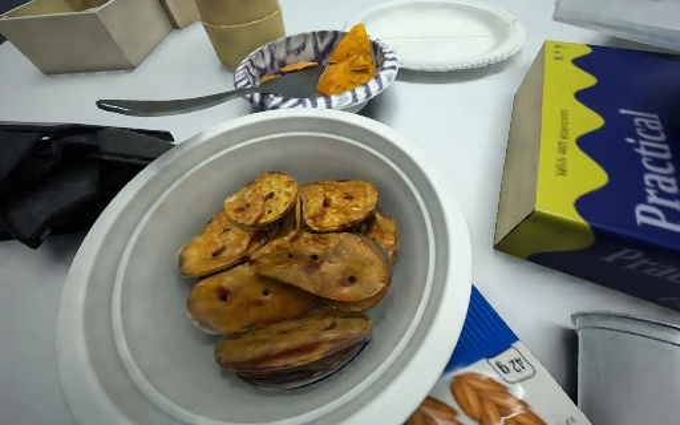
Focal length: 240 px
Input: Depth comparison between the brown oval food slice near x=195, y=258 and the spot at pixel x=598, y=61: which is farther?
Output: the spot at pixel x=598, y=61
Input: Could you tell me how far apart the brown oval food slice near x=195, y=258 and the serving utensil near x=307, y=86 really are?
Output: roughly 180 millimetres
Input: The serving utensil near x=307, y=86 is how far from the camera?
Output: roughly 223 millimetres
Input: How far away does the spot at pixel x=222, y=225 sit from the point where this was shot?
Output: roughly 136 millimetres
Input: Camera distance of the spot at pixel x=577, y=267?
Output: roughly 128 millimetres
